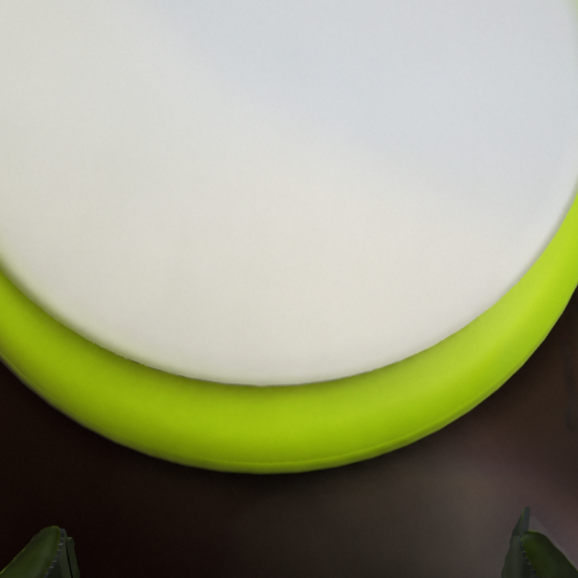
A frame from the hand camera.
So how far away from us is point (65, 73) in this picture, in inches? 4.7 inches
How much depth separates point (48, 557) from point (140, 243), in inches? 0.8 inches
In this picture, how far from the camera is point (102, 124), in inches? 4.6 inches
Could you estimate how far point (188, 320) is from the camera, in inches? 4.3 inches
Where along the depth axis is point (457, 233), counting from the camera, in inches? 4.5 inches
What distance is point (289, 308) from the camera at, in inches? 4.3 inches
